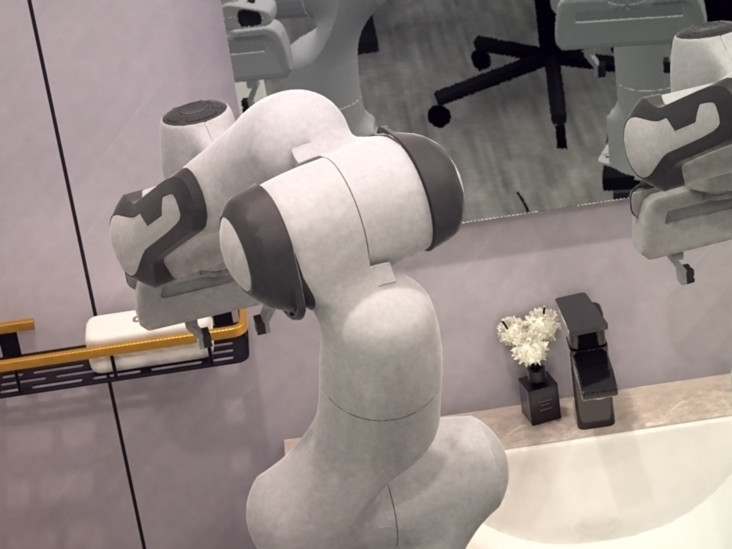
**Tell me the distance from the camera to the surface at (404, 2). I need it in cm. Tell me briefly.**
That's 281cm.

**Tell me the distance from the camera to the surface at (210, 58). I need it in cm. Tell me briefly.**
Depth: 285cm.

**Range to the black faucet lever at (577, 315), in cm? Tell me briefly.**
Approximately 294cm.

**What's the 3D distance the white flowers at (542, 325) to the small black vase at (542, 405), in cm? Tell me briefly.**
That's roughly 11cm.

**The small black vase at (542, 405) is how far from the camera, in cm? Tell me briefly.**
About 303cm from the camera.

